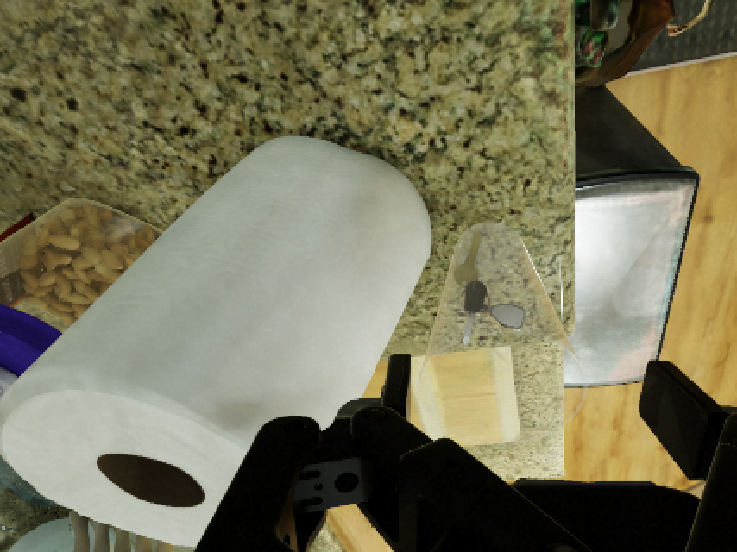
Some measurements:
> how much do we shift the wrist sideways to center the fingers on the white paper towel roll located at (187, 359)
13.6 cm to the left
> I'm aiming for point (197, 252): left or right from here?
left
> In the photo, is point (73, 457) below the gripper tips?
yes
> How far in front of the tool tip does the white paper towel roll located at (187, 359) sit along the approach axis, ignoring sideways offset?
2.0 cm
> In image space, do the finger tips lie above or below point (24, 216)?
below
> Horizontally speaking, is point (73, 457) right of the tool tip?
no
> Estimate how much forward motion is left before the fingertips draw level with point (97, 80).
25.3 cm
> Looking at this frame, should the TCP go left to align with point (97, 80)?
yes
